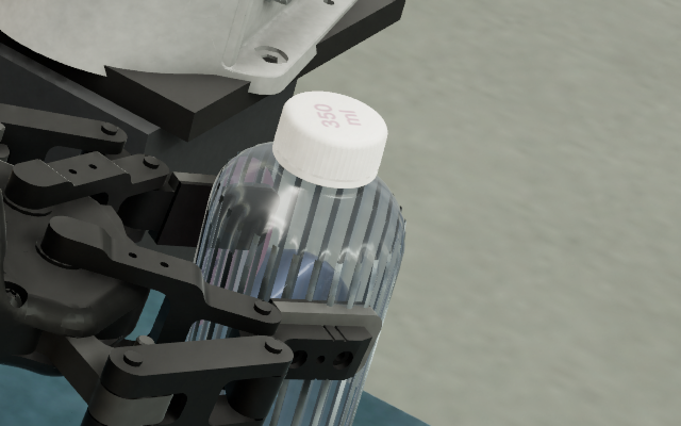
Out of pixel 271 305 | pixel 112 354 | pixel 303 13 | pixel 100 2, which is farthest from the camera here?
pixel 303 13

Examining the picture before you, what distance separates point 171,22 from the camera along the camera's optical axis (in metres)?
0.979

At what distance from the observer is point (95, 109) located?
3.211 ft

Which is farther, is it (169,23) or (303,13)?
(303,13)

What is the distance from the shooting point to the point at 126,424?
54.5cm

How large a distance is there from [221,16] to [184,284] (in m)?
0.422

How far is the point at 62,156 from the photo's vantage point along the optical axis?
99.9 cm

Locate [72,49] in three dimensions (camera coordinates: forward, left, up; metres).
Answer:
(0.979, 0.121, 0.074)

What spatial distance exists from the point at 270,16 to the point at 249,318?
477mm

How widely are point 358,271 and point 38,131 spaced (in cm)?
10.5

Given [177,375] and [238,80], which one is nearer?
[177,375]

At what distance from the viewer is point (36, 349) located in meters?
0.561

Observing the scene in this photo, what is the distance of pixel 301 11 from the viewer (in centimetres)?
107.0

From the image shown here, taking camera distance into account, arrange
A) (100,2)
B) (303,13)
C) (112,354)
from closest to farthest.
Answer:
(112,354), (100,2), (303,13)

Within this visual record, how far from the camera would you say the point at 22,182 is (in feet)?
1.923

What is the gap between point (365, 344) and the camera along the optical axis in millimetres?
612

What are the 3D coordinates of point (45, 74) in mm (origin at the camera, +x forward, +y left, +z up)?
(992, 136, 64)

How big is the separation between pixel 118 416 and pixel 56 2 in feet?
1.522

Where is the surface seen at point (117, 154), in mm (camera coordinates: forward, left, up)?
(651, 67, 17)

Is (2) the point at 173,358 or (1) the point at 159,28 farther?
(1) the point at 159,28

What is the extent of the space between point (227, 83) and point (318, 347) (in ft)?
1.335

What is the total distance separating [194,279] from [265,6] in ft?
1.521

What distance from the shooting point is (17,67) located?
99.3 cm
